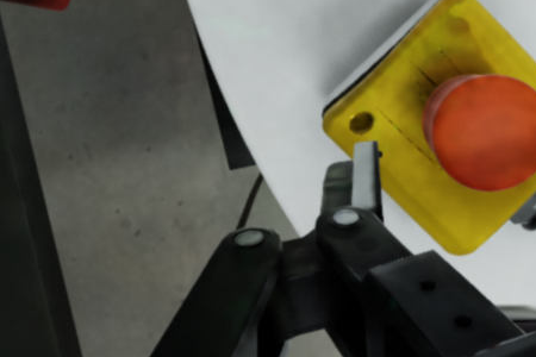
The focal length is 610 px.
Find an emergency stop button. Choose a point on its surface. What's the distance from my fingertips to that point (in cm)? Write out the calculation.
Where the fingertips would meet: at (484, 162), depth ≈ 16.9 cm
Emergency stop button: at (434, 136), depth ≈ 18.9 cm
Ahead = object depth - fingertip depth = 18.9 - 16.9 = 2.0 cm
Right of the fingertips ≈ -1.1 cm
Down from the fingertips ≈ -0.6 cm
Total distance = √(ahead² + right² + down²) = √(2.0² + (-1.1)² + (-0.6)²) = 2.4 cm
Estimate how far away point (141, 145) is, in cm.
101.0
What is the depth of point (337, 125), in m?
0.227
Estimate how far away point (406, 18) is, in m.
0.283
